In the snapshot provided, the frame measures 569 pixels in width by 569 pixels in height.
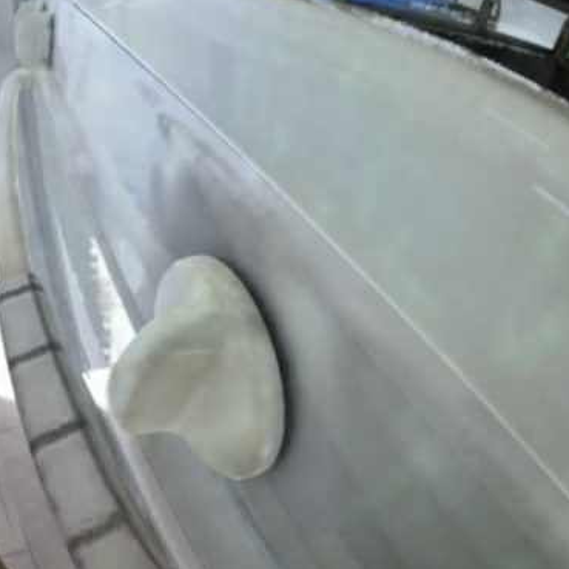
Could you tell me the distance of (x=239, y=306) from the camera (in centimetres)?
8.1

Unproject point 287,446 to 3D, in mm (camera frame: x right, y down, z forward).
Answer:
(1, 33, 86)

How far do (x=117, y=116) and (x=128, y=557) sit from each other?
14.9cm

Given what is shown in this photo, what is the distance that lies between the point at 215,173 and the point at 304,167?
2.6 cm

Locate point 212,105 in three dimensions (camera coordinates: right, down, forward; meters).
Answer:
(-0.017, -0.043, 0.100)

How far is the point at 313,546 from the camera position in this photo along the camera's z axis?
0.279 ft

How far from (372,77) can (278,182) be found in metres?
0.031

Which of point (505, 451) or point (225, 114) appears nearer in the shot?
point (505, 451)

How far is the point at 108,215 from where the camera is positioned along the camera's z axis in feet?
0.558

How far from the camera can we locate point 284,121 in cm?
7.8

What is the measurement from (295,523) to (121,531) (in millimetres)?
68

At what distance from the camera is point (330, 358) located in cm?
7.1

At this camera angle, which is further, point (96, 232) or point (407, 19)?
point (96, 232)

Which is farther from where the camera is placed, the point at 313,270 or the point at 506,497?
the point at 313,270

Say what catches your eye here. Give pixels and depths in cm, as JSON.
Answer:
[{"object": "stove knob", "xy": [199, 398], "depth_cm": 8.9}]

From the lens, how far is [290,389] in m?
0.082

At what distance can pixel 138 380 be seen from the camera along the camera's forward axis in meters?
0.077

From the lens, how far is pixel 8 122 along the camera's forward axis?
322 millimetres
